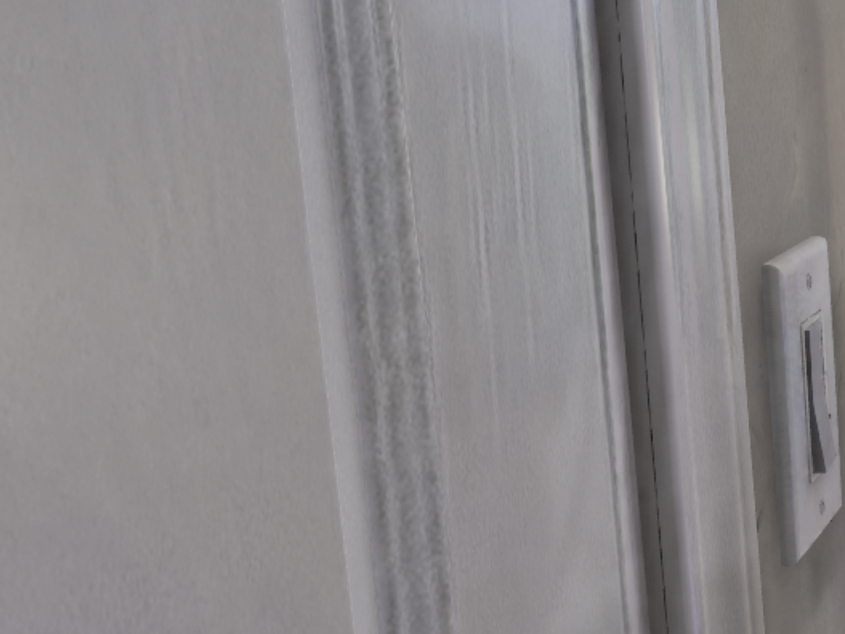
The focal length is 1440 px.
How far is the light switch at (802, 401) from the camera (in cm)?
59.6
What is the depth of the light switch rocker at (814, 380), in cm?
60.2
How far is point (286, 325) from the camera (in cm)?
30.6
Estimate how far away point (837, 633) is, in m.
0.659
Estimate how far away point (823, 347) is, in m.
0.611
